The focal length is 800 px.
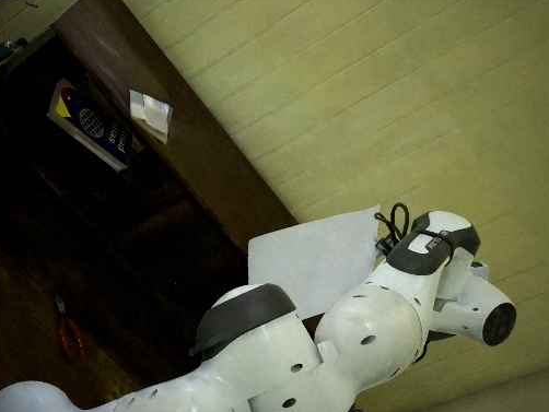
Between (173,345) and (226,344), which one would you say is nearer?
(226,344)

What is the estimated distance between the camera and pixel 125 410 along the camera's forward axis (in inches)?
31.78

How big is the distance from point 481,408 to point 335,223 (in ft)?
2.827

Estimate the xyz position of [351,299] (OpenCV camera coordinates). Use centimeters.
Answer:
(8.4, 10.3, 87.4)

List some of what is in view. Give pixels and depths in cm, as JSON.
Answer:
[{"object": "folded papers", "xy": [140, 112], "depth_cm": 157.2}, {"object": "book", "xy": [91, 119], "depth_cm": 159.9}, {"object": "red pliers", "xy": [60, 304], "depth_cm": 153.4}]

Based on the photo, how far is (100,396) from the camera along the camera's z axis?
153.5cm

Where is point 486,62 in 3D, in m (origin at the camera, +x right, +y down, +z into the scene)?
(0.442, -0.299, 1.671)

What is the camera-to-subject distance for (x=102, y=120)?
5.336 feet

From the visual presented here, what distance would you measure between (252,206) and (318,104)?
27.2 cm

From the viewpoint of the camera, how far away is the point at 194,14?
172.6 cm

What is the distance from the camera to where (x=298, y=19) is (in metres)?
1.691

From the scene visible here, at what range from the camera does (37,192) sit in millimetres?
1625

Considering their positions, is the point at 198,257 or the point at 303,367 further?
the point at 198,257

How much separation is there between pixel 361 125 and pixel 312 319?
1.483ft

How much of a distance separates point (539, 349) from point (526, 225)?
15.46 inches

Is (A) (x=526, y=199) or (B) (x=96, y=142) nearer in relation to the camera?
(B) (x=96, y=142)

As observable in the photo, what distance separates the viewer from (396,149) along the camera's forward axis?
5.974ft

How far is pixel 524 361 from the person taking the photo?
2.101 metres
